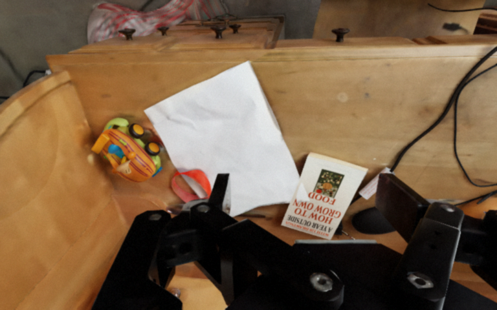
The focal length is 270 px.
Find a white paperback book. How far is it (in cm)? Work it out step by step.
Pixel: (333, 196)
Opposite edges: (297, 186), (348, 206)
Size in the image = √((348 - 297)² + (206 - 186)²) = 55 px
Physical size ≈ 10.5 cm
Depth = focal length × physical size / size in the image = 270 × 10.5 / 55 = 51.5 cm
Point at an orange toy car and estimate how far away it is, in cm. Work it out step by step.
Pixel: (145, 165)
Opposite edges: (105, 126), (151, 176)
Size in the image = √((151 - 105)² + (176 - 126)²) = 68 px
Physical size ≈ 12.3 cm
Depth = focal length × physical size / size in the image = 270 × 12.3 / 68 = 48.8 cm
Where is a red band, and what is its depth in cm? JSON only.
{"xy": [200, 179], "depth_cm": 52.4}
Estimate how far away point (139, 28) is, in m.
1.089
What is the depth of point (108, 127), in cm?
49.4
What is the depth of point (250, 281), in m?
0.100
